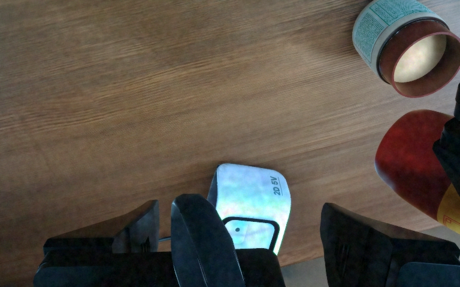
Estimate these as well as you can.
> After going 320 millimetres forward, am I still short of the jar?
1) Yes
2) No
2
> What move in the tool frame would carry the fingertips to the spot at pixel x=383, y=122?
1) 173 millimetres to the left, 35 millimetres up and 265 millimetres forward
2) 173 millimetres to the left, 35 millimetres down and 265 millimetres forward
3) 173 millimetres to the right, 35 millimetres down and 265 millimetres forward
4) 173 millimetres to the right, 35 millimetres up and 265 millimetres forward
3
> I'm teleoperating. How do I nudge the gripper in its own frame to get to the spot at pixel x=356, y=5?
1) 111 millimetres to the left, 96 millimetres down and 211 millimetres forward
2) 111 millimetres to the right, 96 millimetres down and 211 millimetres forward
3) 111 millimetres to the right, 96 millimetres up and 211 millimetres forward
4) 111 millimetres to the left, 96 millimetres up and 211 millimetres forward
3
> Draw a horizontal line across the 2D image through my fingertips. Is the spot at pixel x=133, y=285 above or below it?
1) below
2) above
1
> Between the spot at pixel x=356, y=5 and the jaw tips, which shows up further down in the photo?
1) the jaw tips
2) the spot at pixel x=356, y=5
1
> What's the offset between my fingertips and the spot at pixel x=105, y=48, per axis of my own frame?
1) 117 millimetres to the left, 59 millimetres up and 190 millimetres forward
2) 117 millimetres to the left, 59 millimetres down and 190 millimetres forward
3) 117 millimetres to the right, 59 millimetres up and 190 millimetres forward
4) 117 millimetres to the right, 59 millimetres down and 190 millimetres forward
1
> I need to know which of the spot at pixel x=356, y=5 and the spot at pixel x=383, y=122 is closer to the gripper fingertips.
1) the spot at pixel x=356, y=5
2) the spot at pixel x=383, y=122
1
